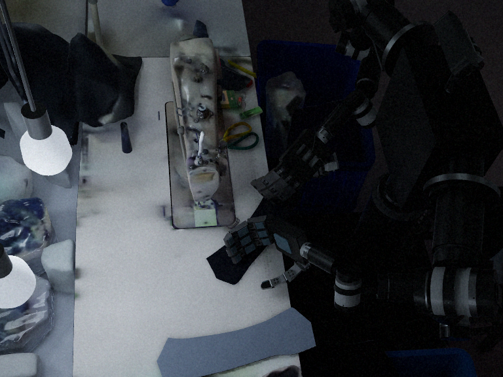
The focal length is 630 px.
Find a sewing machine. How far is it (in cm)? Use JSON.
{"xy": [209, 183], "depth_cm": 172.2}
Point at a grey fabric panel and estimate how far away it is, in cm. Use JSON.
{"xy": [264, 342], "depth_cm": 166.5}
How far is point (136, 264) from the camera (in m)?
1.73
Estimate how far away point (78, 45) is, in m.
2.00
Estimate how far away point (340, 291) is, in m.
1.56
